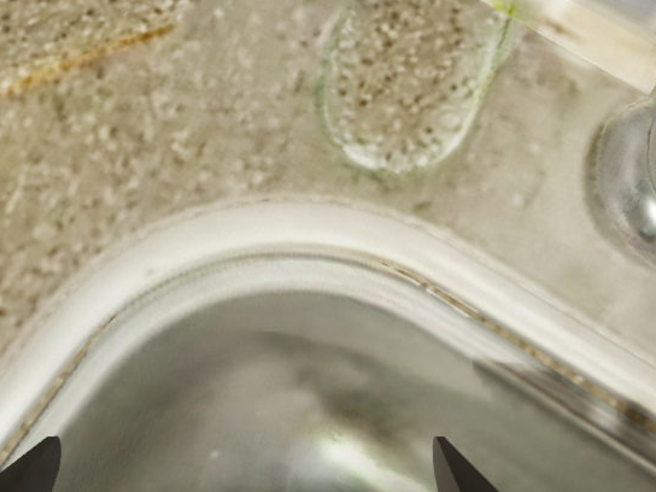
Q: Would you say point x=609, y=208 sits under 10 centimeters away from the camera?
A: No
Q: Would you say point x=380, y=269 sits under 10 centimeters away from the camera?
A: No
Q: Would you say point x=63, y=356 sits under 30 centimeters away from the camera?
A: Yes
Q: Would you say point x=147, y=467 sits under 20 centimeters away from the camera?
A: No
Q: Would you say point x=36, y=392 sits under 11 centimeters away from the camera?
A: No
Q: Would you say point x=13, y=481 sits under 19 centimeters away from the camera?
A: Yes
